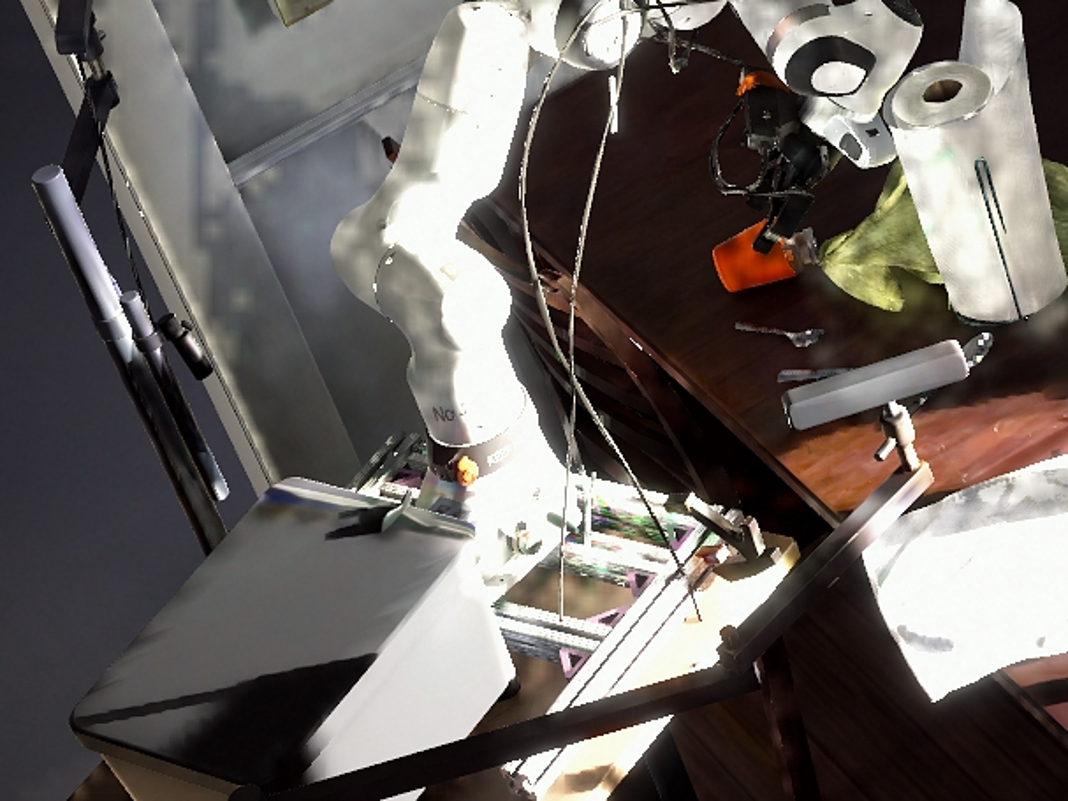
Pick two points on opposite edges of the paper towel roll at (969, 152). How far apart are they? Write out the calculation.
True size ≈ 15.6 cm
Edge pixels: (902, 165), (1037, 141)
Apparent size = sqrt((1037 - 902)^2 + (165 - 141)^2) = 137 px
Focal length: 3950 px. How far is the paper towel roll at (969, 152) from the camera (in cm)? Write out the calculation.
Depth = focal length * true size / apparent size = 3950 * 15.6 / 137 = 449.8 cm
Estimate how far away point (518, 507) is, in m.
4.290
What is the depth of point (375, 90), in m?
5.007
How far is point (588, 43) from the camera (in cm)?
402.8
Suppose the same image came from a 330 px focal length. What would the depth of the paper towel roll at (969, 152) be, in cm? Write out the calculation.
Depth = focal length * true size / apparent size = 330 * 15.6 / 137 = 37.6 cm
